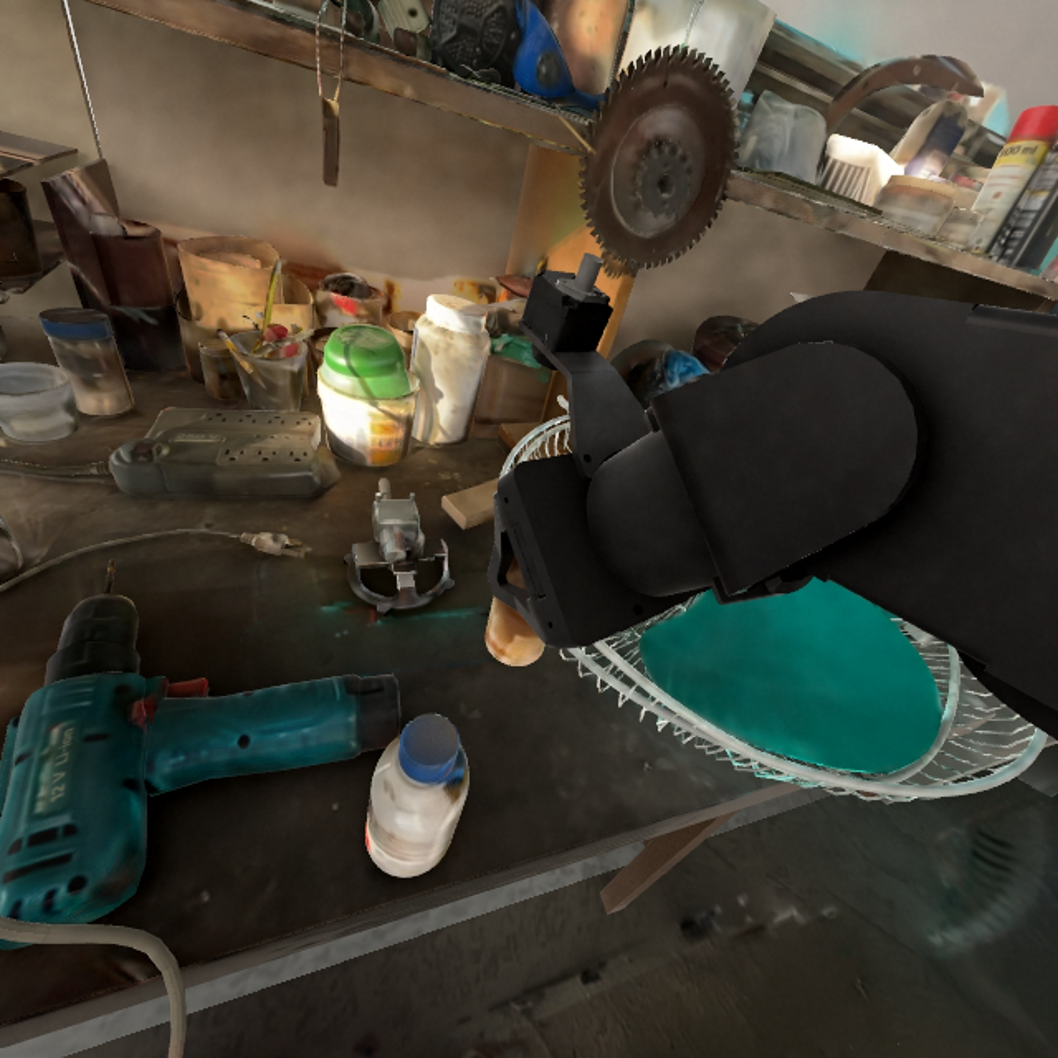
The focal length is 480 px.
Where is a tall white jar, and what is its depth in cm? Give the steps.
Position in the image: (440, 359)
Endpoints: (429, 442), (453, 330)
Apparent size = sqrt((453 - 429)^2 + (442 - 330)^2) = 115 px
Real size ≈ 14.1 cm
Distance from the camera = focal length * real size / apparent size = 480 * 14.1 / 115 = 58.9 cm
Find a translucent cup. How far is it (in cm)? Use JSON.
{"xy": [30, 417], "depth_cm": 44.4}
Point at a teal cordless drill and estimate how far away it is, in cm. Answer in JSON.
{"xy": [108, 733], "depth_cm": 24.4}
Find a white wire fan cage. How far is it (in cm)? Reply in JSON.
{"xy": [1002, 772], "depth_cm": 27.7}
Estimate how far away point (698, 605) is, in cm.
40.1
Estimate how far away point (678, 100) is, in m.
0.447
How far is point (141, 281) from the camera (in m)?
0.556
